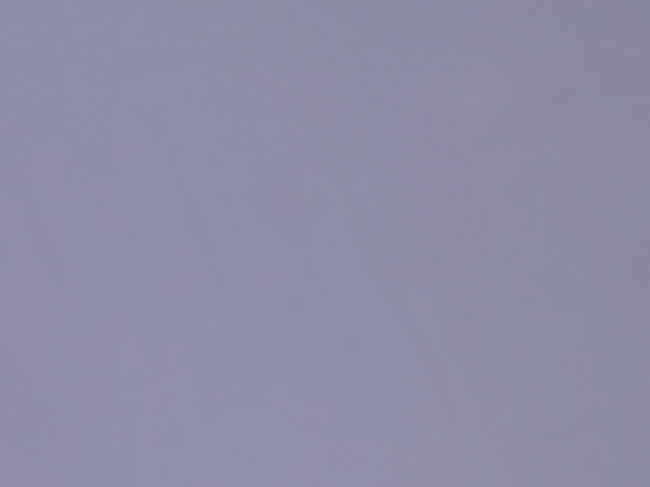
The vector from the surface at [450, 353] to the surface at [225, 309] has a length of 2.5 in.
The straight-line distance between the surface at [558, 329] and the surface at [203, 16] is 5.1 in.
The camera is separated from the surface at [450, 353] by 21.5 in.
The camera sees the surface at [225, 309] at a depth of 20.8 in.
The distance between the lens and the surface at [432, 190] is 21.4 in.
The estimated depth of the surface at [351, 1] from the camera is 21.0 in.
From the lens, the surface at [558, 329] is about 21.9 in away.
